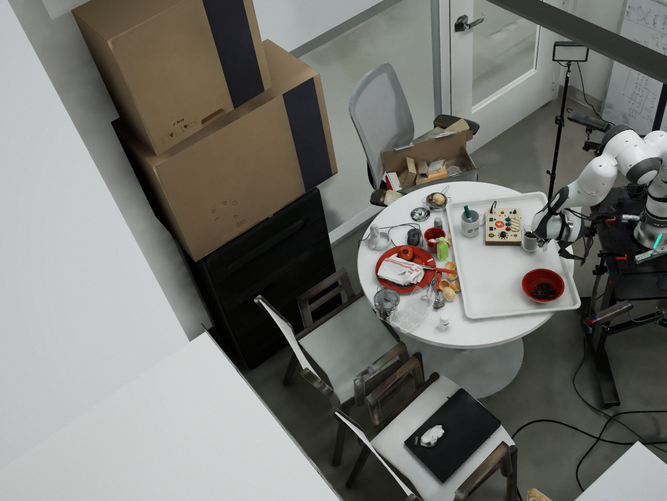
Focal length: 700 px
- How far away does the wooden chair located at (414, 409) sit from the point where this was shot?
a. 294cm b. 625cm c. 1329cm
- a
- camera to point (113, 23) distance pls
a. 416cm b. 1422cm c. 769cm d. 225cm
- d
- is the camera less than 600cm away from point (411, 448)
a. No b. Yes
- b
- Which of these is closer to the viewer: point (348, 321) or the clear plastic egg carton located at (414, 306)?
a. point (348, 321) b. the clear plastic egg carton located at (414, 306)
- b
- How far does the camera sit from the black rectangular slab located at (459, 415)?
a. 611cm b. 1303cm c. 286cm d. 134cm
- c
